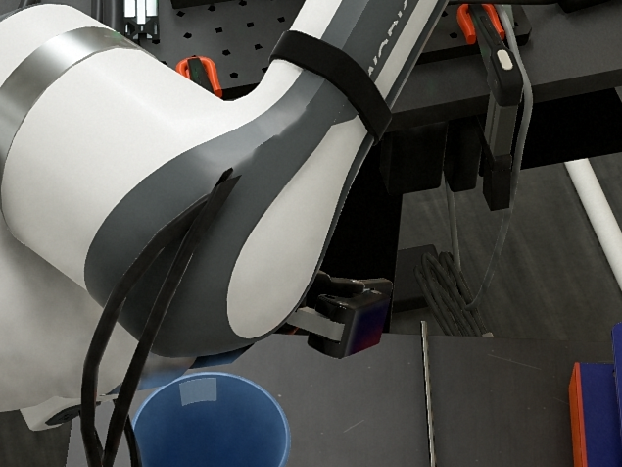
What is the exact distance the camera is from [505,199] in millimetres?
1372

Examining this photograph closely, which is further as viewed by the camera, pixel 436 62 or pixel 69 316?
pixel 436 62

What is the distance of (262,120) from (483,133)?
0.72 meters

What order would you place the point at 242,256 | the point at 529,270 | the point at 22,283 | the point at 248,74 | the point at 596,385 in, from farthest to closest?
the point at 529,270 → the point at 248,74 → the point at 596,385 → the point at 22,283 → the point at 242,256

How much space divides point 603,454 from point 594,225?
138.9cm

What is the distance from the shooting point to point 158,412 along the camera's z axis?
1.02 meters

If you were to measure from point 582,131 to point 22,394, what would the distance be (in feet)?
2.91

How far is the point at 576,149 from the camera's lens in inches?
59.95

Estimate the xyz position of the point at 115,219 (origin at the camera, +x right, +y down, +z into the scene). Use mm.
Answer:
(-75, -5, 655)

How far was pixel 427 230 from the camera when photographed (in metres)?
2.49

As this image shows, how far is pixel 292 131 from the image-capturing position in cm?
66.0

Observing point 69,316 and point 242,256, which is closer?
point 242,256

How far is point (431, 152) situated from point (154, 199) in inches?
29.31

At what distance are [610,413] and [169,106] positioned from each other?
54.2 cm

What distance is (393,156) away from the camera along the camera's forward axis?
1367mm

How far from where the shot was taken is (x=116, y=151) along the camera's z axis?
0.66 metres

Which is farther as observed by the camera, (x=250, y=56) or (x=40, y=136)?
(x=250, y=56)

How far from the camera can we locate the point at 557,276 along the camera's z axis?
244.1 centimetres

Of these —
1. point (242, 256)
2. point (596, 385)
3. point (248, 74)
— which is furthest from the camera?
point (248, 74)

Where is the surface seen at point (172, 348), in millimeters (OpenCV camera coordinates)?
(-54, 45, 675)

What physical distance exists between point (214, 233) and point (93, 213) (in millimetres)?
52

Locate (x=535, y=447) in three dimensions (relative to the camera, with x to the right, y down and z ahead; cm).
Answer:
(14.8, 14.2, 114.5)

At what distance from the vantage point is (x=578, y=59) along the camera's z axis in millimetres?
1362
